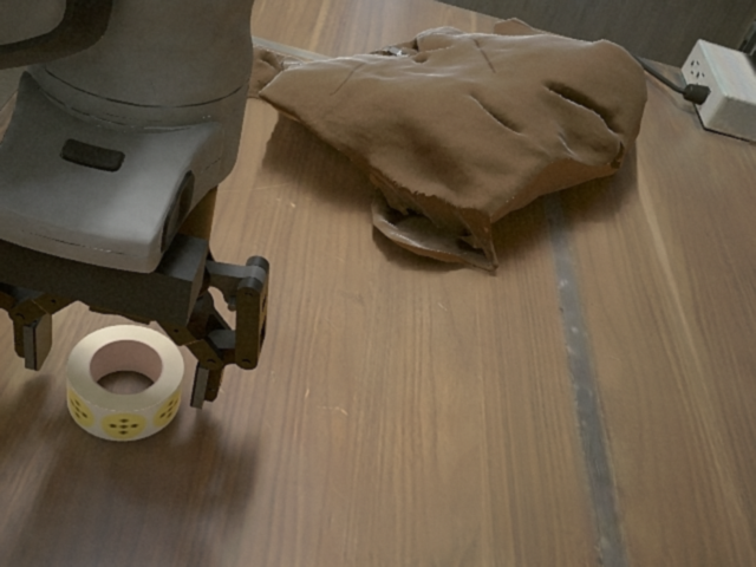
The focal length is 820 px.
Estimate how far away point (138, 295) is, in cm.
31.5
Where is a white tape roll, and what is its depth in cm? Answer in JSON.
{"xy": [82, 373], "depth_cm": 45.0}
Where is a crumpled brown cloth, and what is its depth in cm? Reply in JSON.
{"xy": [476, 124], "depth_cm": 61.5}
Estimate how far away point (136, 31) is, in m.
0.283
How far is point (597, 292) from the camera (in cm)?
65.9
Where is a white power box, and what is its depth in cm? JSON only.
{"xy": [705, 67], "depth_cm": 94.9}
